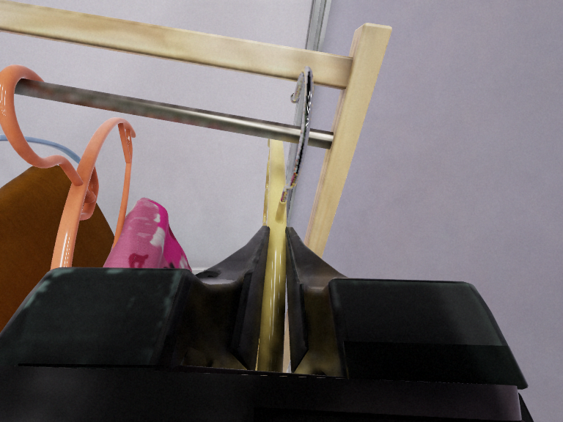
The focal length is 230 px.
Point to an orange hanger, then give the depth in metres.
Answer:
(80, 177), 0.193 metres

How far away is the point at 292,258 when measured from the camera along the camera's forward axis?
95 mm

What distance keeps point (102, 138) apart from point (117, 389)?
288 millimetres

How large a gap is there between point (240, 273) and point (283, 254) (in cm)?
5.9

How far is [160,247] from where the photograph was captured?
0.942 ft

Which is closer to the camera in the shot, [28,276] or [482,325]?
[482,325]

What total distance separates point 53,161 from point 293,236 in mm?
171

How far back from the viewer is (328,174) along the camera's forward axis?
0.13m

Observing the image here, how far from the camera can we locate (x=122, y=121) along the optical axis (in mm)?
305

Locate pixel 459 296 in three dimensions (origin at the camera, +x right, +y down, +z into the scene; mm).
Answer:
(24, 12, 32)

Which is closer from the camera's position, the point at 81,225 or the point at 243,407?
the point at 243,407

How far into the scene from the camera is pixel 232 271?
2.95 inches

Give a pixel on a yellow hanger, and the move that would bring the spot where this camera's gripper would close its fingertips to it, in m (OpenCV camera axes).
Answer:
[276, 295], offset (0.000, 0.034, -0.023)

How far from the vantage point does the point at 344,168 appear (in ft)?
0.42

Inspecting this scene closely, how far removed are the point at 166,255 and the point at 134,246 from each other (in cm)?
6.2

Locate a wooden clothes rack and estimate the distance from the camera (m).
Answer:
[86,28], 0.115 m

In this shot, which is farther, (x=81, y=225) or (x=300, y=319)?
(x=81, y=225)

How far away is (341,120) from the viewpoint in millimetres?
117

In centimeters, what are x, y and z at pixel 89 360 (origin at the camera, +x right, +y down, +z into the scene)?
(-2.1, 1.7, 2.6)

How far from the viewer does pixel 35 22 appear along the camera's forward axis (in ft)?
0.38

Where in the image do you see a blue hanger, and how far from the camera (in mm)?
(72, 153), 376 mm
